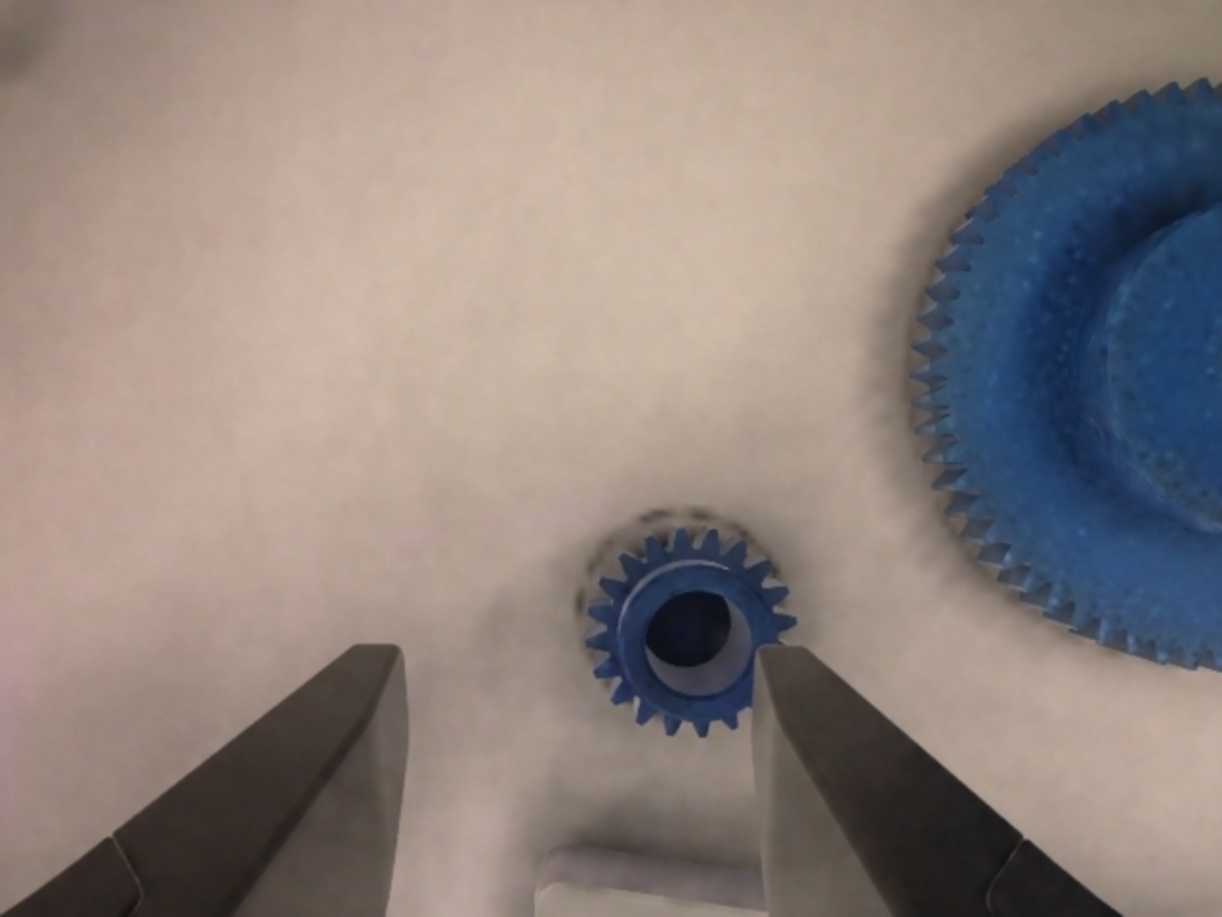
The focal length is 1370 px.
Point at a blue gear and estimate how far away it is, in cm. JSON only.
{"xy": [657, 575], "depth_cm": 13.3}
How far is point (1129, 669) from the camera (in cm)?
15.3
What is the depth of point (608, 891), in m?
0.139
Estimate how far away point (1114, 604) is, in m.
0.143
